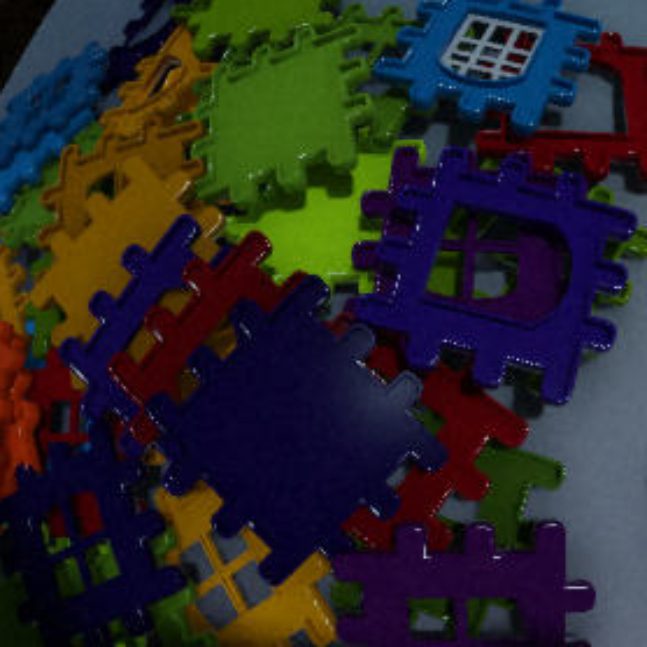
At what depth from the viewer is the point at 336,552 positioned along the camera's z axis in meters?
0.12

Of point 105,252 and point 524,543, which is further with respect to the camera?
point 105,252

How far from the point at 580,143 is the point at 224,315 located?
9.7cm

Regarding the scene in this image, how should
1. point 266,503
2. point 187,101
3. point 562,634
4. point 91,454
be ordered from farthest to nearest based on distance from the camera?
point 187,101, point 91,454, point 266,503, point 562,634

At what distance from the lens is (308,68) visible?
16.3 centimetres

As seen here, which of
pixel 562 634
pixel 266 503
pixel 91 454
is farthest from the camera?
pixel 91 454

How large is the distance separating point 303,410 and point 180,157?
0.09 metres

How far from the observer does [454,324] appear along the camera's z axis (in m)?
0.12

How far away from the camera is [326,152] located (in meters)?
0.15

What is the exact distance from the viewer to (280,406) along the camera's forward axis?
129 millimetres

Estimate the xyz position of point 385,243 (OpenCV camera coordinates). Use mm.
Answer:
(13, -18, 133)

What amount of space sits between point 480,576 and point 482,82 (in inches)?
4.74

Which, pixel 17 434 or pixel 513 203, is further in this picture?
pixel 17 434

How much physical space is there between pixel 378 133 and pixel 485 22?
4.9 cm

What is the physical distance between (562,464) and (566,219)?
5.5cm

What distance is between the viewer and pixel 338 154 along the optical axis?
148 mm

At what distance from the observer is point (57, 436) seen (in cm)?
16.5

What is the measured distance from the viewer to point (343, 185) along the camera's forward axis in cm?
16.2

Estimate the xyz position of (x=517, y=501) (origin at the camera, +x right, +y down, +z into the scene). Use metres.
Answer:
(0.042, 0.039, 0.124)

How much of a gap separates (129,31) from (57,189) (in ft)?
0.30

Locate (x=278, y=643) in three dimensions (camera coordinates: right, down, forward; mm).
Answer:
(-14, 72, 126)

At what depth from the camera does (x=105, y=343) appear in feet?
0.48

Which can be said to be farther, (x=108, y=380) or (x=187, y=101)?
(x=187, y=101)
